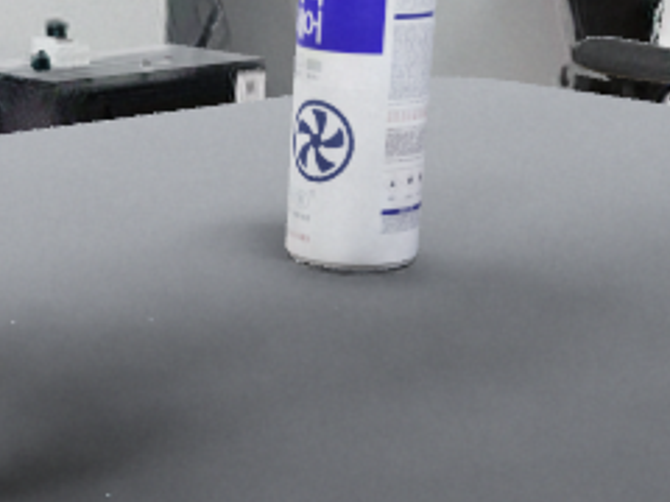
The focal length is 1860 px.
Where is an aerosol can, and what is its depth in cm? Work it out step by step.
Position in the image: (372, 143)
Edges: (296, 48), (432, 58)
Size in the image = sqrt((432 - 296)**2 + (58 - 48)**2) = 136 px
Physical size ~ 5.9 cm
Distance = focal length * physical size / size in the image = 1860 * 5.9 / 136 = 80.7 cm
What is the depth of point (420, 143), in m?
0.826
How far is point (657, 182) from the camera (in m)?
1.053
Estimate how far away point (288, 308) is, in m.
0.779
